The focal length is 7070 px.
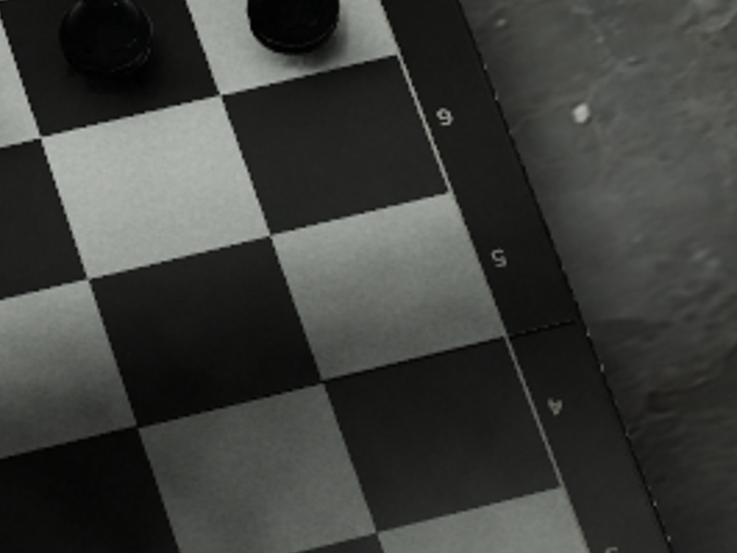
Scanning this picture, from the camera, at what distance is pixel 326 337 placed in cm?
117.4

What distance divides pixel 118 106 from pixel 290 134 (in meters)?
0.03

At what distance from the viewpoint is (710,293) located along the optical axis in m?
1.20

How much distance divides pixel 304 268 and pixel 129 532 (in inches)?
2.40

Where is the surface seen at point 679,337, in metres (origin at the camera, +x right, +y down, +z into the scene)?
(0.053, 0.010, 1.194)

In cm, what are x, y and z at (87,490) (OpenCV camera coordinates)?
(-4.6, 3.5, 115.6)

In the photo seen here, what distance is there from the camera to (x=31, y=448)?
1.16 metres

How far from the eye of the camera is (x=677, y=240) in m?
1.21

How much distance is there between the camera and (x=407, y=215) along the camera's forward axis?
1.19m

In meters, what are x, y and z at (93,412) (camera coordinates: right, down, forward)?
(-0.045, 0.022, 1.166)

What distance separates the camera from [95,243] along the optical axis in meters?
1.19

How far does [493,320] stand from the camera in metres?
1.18

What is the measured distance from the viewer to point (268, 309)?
1178mm

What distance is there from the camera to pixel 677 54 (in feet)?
4.04

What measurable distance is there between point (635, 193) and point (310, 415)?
83 mm
